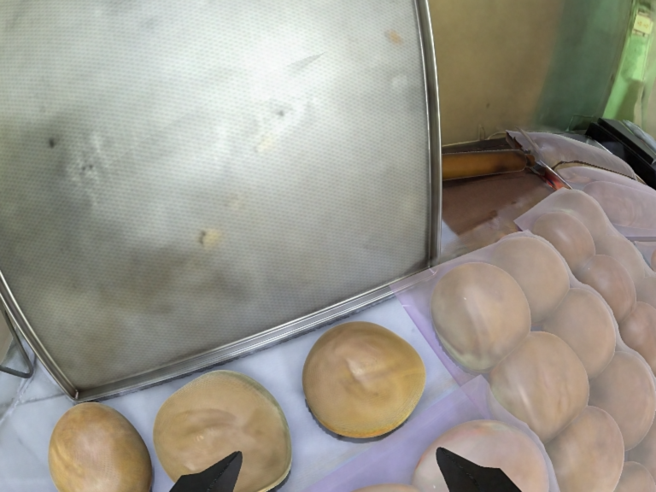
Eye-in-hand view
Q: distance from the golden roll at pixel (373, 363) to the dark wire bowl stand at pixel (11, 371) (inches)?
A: Around 16.1 inches.
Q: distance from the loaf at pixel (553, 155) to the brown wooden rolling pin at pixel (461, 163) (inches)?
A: Around 9.8 inches.
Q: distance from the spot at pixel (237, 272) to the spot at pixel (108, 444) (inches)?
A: Around 7.8 inches.
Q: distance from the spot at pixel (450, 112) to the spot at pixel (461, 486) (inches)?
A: Around 23.5 inches.
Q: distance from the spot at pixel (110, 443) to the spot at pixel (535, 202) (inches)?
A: Around 27.0 inches.
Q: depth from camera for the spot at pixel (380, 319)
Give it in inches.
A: Estimated at 12.2 inches.
